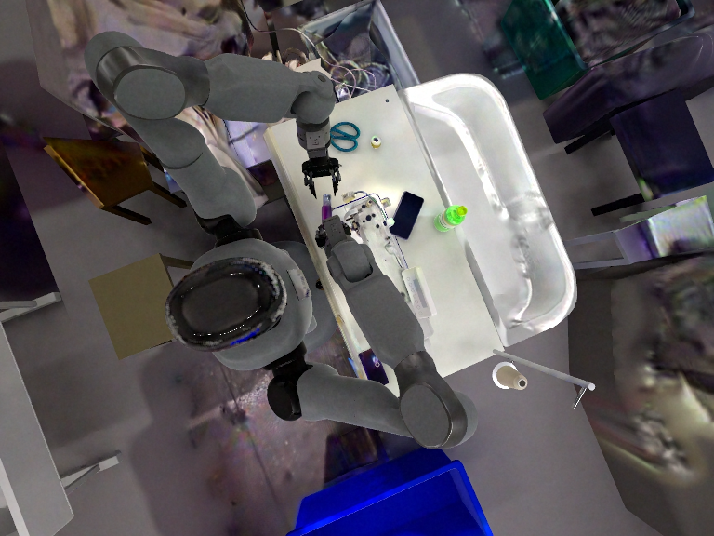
Tell me whether the teal handled scissors @ (354, 140) is closer to the camera than the point at (579, 20). Return a boolean.

True

In terms of distance from the camera, by what margin does the wooden stool @ (151, 283) exceed the point at (417, 327)?

0.92 meters

How much farther into the scene does the dark smartphone @ (403, 231) lie than the point at (388, 421)?

0.71 meters

Which is farther away in this picture, the point at (502, 301) or the green plastic bottle @ (443, 221)?

The point at (502, 301)

Report the depth value at the point at (75, 2).

1.54 meters

Which would the camera see as farther away: the point at (544, 6) or the point at (258, 316)?

The point at (544, 6)

